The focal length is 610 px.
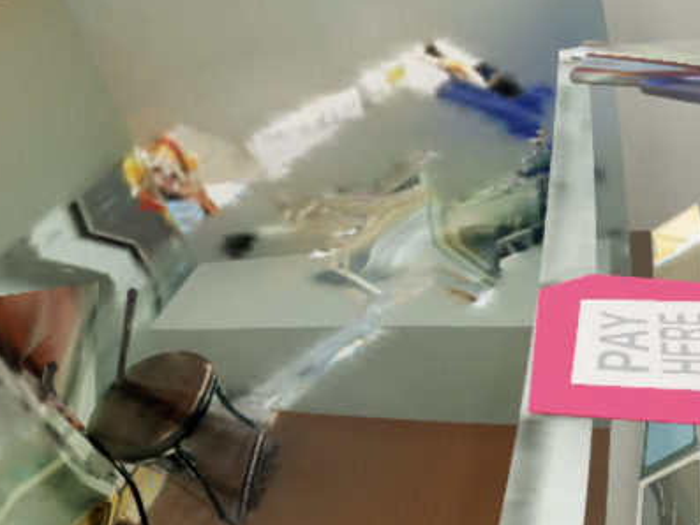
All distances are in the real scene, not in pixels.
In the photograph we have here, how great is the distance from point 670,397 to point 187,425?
52.76 inches

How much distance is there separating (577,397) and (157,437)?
4.418 feet

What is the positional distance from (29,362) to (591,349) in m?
1.43

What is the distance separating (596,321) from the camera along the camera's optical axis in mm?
264

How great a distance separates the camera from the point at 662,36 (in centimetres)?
164.9

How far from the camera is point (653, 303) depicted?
0.26 metres

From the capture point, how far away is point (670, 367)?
0.23 metres

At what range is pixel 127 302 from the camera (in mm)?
1090

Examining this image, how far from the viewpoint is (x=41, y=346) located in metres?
1.39

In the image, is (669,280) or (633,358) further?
(669,280)

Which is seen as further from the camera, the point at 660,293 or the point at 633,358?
the point at 660,293

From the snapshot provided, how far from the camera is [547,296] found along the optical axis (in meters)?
0.29

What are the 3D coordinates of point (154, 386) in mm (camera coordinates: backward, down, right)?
(-1581, 329, -533)

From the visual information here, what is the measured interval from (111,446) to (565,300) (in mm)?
1416

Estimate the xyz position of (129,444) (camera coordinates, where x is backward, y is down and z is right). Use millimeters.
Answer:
(-1410, 443, -552)

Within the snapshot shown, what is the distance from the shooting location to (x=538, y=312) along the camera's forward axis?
0.28m

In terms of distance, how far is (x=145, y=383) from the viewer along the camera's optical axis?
160.8cm

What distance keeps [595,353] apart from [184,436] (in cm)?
128.9

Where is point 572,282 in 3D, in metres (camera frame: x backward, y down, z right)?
(-0.293, 0.009, 0.111)

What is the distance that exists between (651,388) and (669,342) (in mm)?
29
